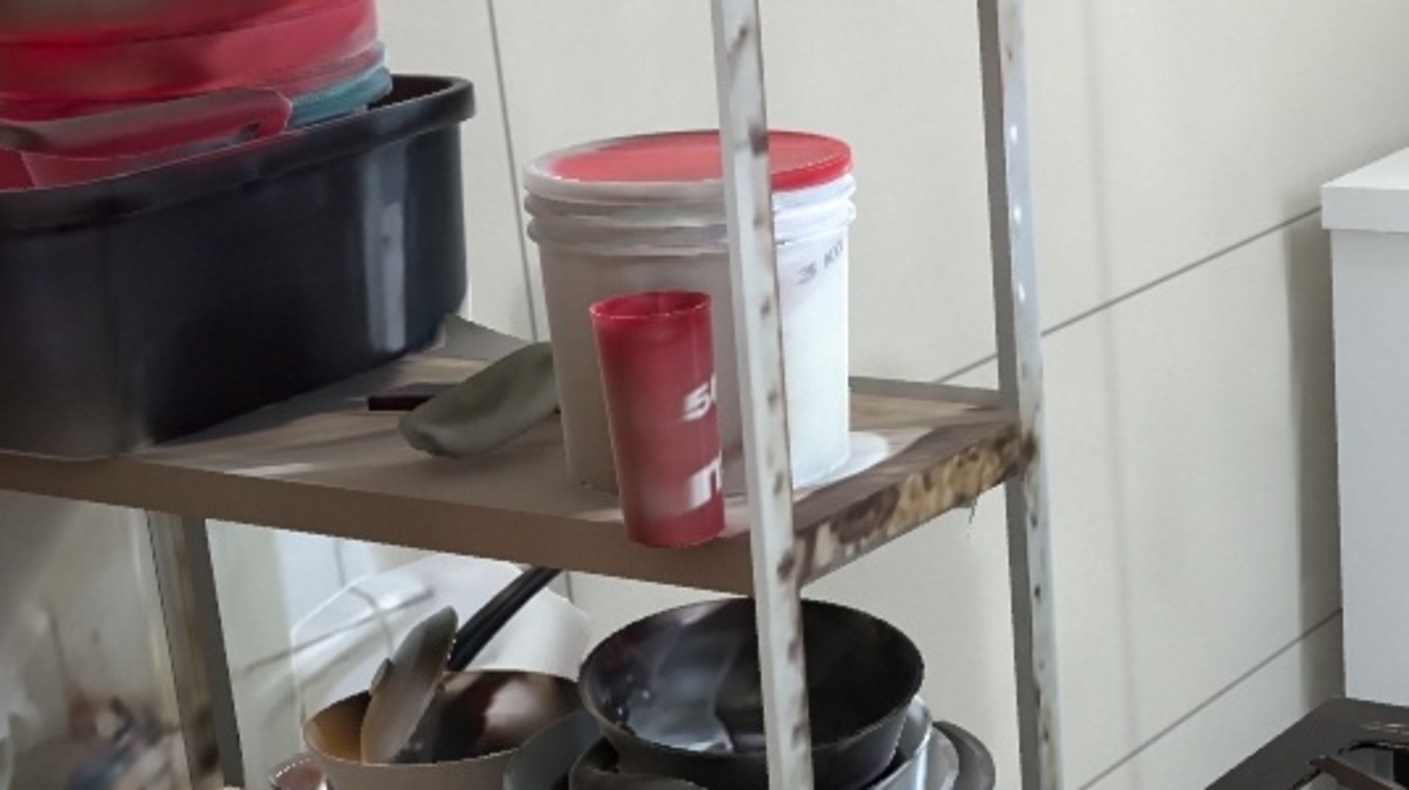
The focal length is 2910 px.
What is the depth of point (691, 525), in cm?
160.4
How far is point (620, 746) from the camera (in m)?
1.816
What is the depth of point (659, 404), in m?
1.575
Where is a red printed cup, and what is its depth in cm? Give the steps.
Position in the image: (636, 354)
Edges: (650, 292), (665, 547)
Span in pixels = √((665 - 650)² + (547 - 292)²) = 255 px
True span ≈ 14.3 cm
Depth = focal length × true span / span in pixels = 2910 × 14.3 / 255 = 163.2 cm
